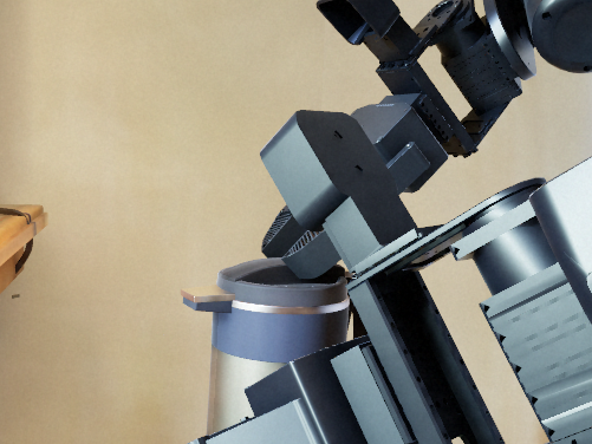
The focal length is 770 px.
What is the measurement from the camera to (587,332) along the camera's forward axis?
26.3 cm

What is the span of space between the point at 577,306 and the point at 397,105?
35.4cm

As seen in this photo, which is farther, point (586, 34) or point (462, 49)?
point (462, 49)

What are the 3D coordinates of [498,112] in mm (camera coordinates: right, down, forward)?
(169, -91, 646)

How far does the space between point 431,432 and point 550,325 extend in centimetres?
6.7

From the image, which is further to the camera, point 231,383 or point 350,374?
point 231,383

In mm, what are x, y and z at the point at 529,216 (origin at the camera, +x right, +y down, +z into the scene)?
(83, -2, 274)

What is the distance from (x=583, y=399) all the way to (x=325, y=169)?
13.3 centimetres

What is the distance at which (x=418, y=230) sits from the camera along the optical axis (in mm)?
305

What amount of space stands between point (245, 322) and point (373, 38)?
240 mm

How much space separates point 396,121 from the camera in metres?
0.578

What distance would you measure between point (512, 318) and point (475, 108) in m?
0.410

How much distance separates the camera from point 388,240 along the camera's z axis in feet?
1.058

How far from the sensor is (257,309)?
0.541 meters

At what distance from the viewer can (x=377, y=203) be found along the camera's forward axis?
0.334 meters

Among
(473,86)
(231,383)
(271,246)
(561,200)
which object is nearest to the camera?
(561,200)

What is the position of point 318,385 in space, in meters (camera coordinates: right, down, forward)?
(0.009, 0.068, 0.321)

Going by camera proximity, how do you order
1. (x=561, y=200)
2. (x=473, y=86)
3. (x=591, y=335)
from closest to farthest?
(x=561, y=200), (x=591, y=335), (x=473, y=86)

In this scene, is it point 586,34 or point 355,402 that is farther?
point 586,34

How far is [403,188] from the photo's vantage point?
1.891 feet

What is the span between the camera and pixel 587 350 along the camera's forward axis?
0.264 metres

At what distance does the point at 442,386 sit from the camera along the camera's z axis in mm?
334

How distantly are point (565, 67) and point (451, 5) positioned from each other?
106 mm
